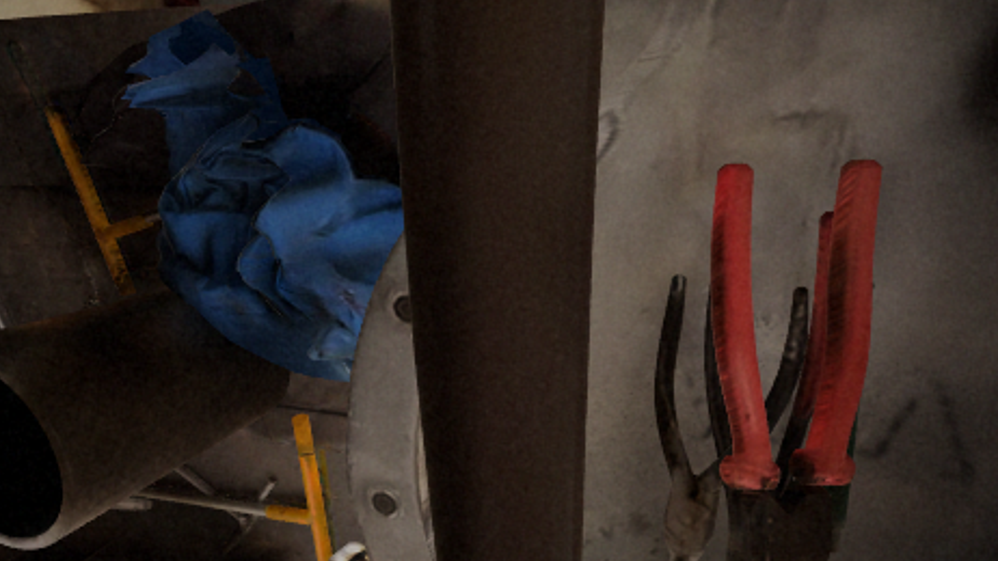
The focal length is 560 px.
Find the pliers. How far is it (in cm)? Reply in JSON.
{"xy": [688, 512], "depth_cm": 23.5}
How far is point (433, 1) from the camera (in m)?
0.050
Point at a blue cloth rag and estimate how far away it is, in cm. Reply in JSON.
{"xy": [294, 303], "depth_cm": 26.3}
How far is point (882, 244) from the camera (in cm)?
19.8
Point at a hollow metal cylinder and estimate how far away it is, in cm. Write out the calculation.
Location: (147, 372)
Edges: (44, 319), (145, 487)
Apparent size = √((145 - 44)² + (487 - 319)²) = 196 px
Real size ≈ 8.8 cm
Depth = focal length · real size / apparent size = 560 · 8.8 / 196 = 25.1 cm
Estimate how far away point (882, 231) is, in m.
0.195
